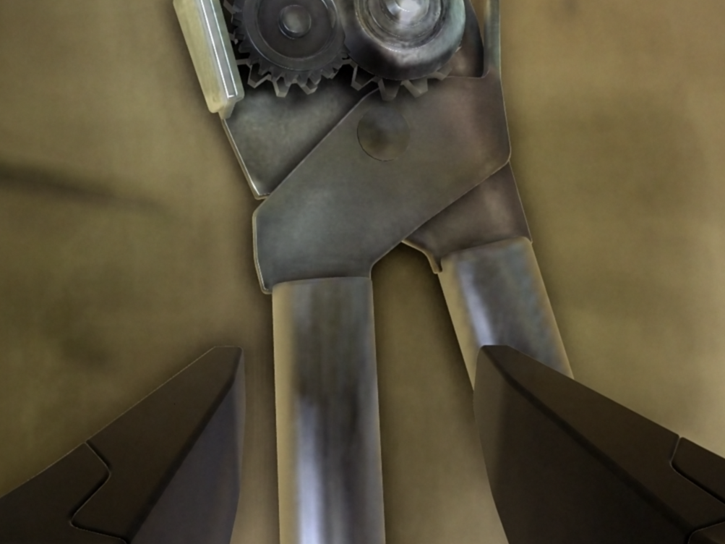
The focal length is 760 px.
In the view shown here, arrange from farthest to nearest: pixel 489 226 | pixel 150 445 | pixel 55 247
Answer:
pixel 489 226 > pixel 55 247 > pixel 150 445

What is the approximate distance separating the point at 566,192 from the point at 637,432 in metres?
0.086

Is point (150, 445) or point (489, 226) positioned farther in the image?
point (489, 226)

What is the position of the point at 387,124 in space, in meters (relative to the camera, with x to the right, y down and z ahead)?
(0.004, -0.024, 0.126)

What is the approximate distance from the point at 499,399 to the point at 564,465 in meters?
0.018

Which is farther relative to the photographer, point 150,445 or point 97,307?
point 97,307

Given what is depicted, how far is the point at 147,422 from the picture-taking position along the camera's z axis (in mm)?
78

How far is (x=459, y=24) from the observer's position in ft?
0.403

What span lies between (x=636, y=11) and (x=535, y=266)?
2.93 inches

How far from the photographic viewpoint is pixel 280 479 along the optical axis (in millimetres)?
114

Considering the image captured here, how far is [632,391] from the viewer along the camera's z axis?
0.159m

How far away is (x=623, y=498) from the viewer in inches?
2.69

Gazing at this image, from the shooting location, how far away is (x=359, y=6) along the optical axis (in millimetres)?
119

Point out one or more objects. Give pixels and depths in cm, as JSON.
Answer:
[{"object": "metal can opener", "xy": [348, 137], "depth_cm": 12.4}]

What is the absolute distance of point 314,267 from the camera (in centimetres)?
12.0

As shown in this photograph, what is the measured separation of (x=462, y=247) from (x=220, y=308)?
0.142 feet

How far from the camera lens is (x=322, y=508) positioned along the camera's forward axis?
0.359 feet

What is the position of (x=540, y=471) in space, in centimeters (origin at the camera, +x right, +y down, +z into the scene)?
(2.0, 2.2, 8.5)
